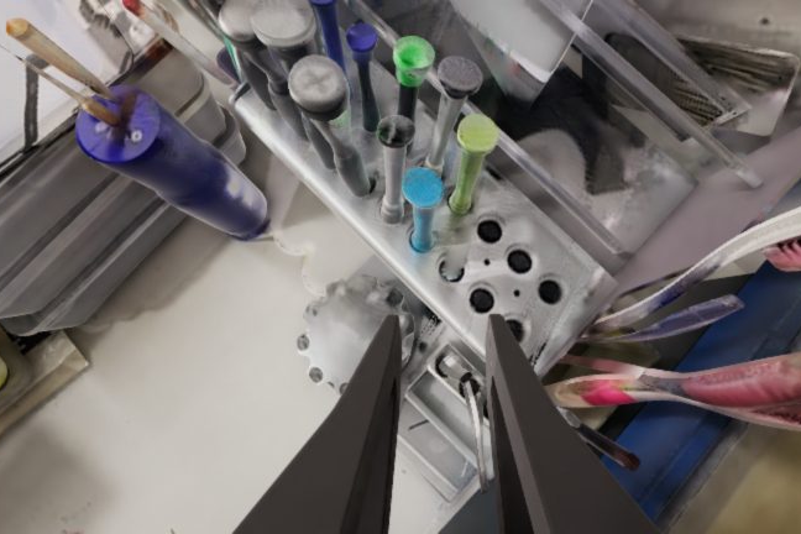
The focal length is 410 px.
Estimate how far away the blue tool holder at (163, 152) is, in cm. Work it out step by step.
Physical span ≈ 3.6 cm
Edges: (106, 168), (150, 95)
Span in pixels = √((150 - 106)² + (168 - 95)²) = 85 px
Depth = focal length · physical span / span in pixels = 410 · 3.6 / 85 = 17.4 cm
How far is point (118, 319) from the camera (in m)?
0.277
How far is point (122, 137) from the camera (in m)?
0.170
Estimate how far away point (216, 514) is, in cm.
26.2
